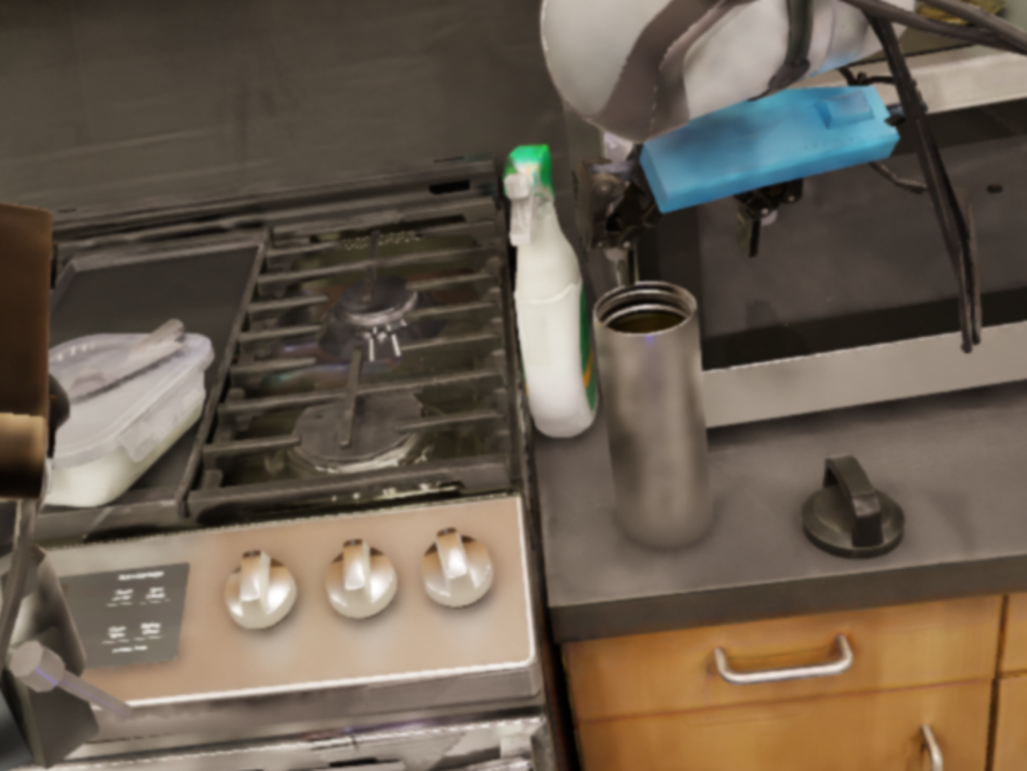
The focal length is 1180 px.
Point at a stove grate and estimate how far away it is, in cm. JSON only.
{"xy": [496, 418], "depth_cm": 93.5}
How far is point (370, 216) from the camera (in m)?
1.30
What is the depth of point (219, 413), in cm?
101.2
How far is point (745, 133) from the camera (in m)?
0.64
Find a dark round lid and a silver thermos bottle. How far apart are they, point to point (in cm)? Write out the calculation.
Dark round lid: at (852, 506), depth ≈ 85.8 cm
Silver thermos bottle: at (674, 464), depth ≈ 87.4 cm
Gap across the image ≈ 12.9 cm
Depth gap = 87.4 − 85.8 = 1.6 cm
Total distance = √(gap across the image² + depth gap²) = √(12.9² + 1.6²) = 13.0 cm
